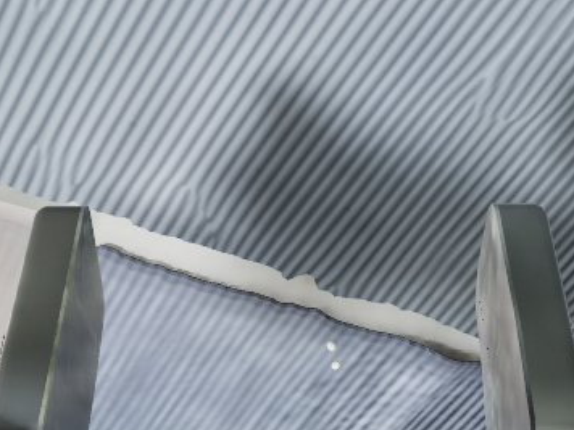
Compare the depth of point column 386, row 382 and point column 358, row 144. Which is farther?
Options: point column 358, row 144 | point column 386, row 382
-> point column 386, row 382
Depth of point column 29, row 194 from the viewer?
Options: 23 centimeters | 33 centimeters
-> 23 centimeters
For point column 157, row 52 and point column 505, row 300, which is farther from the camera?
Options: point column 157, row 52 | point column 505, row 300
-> point column 157, row 52
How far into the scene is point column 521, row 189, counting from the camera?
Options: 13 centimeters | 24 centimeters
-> 24 centimeters
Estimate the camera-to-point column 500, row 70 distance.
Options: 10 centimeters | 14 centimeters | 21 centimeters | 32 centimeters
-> 21 centimeters
